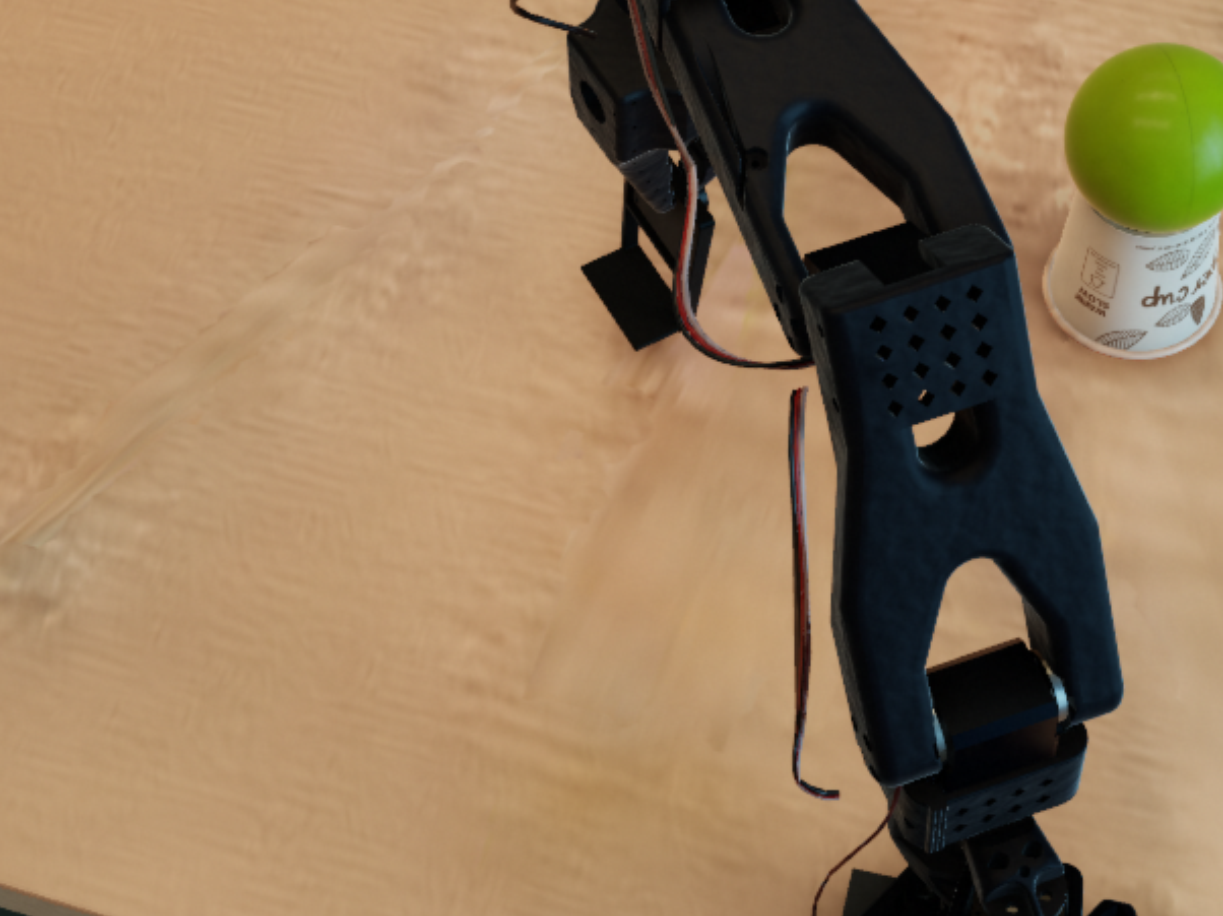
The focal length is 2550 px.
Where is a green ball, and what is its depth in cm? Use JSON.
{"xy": [1191, 163], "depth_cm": 80.8}
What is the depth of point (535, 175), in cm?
96.0
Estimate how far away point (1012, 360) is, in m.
0.619
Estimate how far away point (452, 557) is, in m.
0.870
